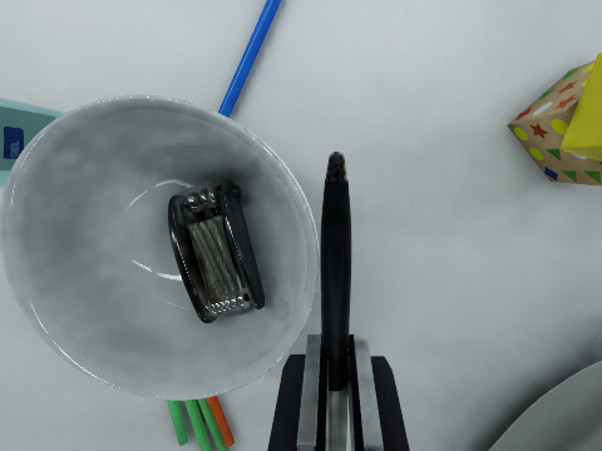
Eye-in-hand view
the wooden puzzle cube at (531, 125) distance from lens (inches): 6.8
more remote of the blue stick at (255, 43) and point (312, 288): blue stick at (255, 43)
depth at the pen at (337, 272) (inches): 3.2
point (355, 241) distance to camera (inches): 8.8
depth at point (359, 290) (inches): 9.1
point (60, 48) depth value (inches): 8.7
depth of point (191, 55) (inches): 8.3
